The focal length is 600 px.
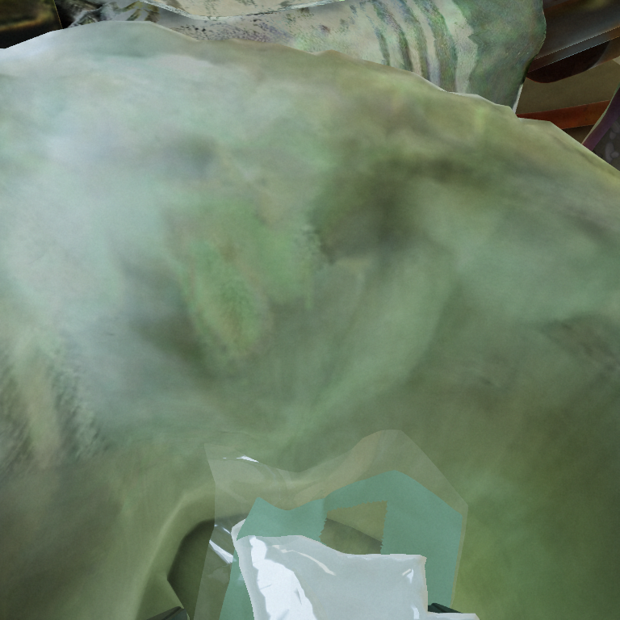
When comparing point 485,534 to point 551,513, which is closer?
point 551,513

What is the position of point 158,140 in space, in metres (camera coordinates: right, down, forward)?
(-0.028, -0.032, 0.112)

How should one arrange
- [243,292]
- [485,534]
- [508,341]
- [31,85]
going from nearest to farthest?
[31,85] → [243,292] → [508,341] → [485,534]

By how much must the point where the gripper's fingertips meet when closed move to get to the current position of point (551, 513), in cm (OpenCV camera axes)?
(7.4, -1.7, 2.9)

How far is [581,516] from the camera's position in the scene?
163 millimetres

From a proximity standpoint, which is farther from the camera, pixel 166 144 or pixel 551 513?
pixel 551 513

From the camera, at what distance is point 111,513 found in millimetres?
152

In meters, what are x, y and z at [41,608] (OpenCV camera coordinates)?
(-0.061, 0.068, 0.136)

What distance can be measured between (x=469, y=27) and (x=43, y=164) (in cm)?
21.3

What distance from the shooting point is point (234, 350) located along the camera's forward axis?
0.131m

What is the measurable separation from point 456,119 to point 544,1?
0.645 feet

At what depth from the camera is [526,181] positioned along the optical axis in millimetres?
131

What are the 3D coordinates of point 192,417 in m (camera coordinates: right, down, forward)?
(-0.031, 0.028, 0.155)

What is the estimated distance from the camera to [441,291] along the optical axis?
15.4 cm

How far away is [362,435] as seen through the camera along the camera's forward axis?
18.9cm

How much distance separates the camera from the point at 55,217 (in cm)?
11.1

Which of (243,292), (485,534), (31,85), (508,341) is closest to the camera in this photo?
(31,85)

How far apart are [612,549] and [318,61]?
0.135 meters

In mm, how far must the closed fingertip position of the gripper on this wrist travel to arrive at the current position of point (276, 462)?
45

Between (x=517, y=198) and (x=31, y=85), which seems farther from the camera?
(x=517, y=198)

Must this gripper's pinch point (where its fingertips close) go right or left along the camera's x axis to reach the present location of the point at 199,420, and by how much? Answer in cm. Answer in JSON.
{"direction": "left", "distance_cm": 2.8}

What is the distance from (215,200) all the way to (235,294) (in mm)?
20

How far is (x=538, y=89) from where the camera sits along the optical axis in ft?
1.623

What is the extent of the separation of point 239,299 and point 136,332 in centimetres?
2.2

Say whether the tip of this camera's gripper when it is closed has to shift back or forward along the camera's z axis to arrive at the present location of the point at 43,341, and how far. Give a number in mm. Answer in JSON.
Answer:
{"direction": "back", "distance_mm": 34}

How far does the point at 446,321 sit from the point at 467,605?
0.142 m

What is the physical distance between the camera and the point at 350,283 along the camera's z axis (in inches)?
5.44
